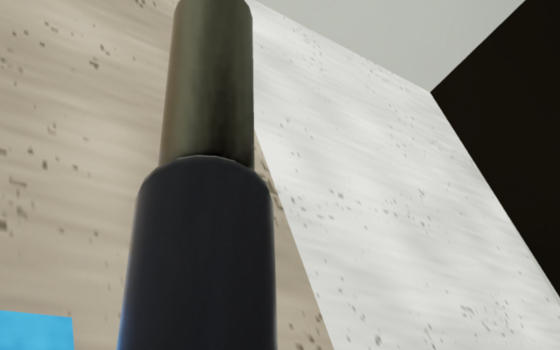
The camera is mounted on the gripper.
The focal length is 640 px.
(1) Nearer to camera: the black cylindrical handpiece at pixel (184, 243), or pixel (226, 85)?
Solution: The nearer one is the black cylindrical handpiece at pixel (184, 243).
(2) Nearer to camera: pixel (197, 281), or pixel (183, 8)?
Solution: The nearer one is pixel (197, 281).
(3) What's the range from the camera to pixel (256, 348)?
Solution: It's 0.110 m away.
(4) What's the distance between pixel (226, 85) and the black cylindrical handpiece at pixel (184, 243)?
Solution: The distance is about 0.047 m.
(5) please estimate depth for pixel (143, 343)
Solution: It's roughly 0.108 m from the lens.
